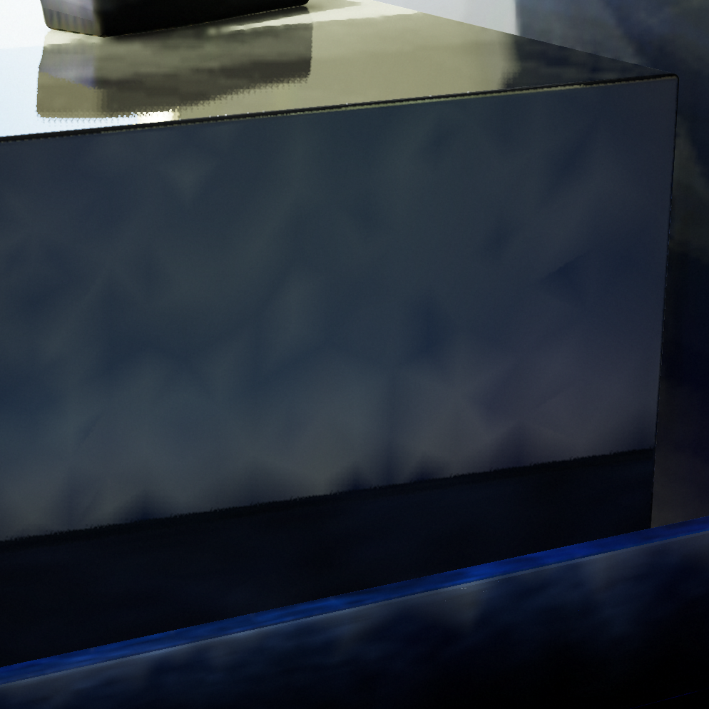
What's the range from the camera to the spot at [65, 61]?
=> about 1.51 metres
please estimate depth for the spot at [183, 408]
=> about 1.39 metres
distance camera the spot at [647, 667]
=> about 1.51 metres
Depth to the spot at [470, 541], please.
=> about 1.52 metres
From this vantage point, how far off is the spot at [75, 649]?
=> about 1.39 metres
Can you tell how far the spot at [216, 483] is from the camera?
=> about 1.41 metres
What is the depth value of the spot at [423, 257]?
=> about 1.45 metres
